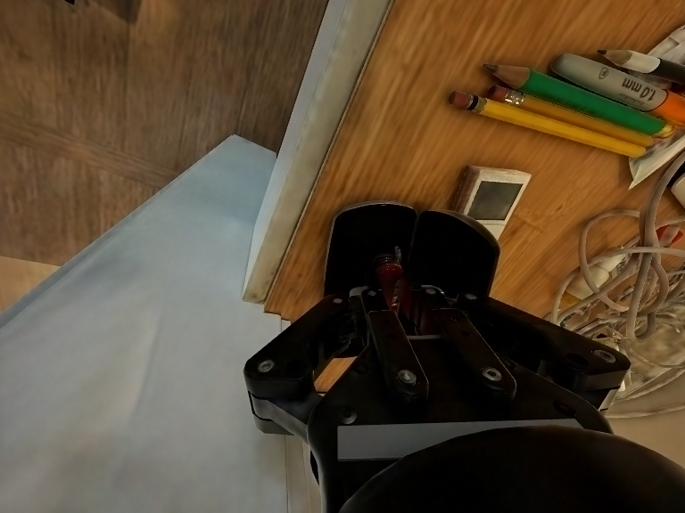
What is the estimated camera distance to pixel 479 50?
12.6cm

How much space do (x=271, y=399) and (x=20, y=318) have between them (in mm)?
139

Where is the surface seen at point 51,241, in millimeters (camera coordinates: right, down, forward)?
(-960, -49, 781)

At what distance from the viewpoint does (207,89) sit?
0.668 m

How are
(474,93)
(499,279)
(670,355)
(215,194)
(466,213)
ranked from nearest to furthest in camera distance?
(474,93) < (466,213) < (499,279) < (215,194) < (670,355)

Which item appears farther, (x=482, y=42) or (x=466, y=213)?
(x=466, y=213)

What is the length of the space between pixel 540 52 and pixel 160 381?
0.271 metres

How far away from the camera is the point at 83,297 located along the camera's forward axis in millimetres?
137

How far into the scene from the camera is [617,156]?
18.8cm

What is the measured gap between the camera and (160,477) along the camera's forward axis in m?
0.093

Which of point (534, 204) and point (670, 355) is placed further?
point (670, 355)

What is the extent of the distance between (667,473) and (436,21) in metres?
0.166

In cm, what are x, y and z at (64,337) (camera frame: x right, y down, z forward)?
(-13.7, 4.0, 11.7)

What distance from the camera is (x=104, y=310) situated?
13.6cm

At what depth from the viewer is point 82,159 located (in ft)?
2.255

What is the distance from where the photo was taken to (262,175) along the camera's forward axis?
0.505 metres

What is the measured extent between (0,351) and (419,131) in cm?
22.9
